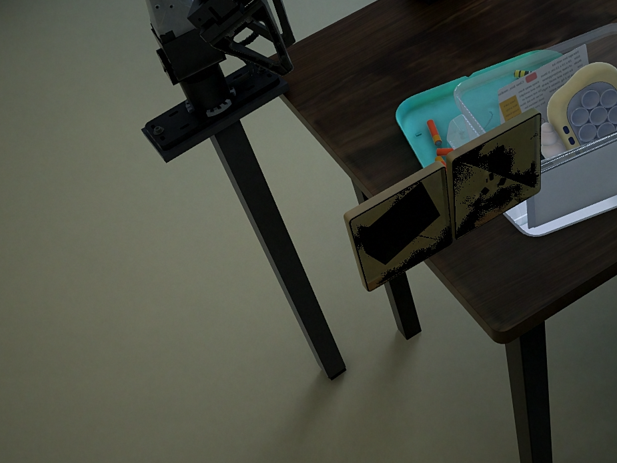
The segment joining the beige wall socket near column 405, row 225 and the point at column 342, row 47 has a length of 662 millimetres.
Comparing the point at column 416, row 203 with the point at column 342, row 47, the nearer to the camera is the point at column 416, row 203.
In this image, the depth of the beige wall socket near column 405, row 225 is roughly 578 millimetres.
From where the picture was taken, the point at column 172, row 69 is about 1025 millimetres away.
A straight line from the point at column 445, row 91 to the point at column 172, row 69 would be 366 millimetres long.
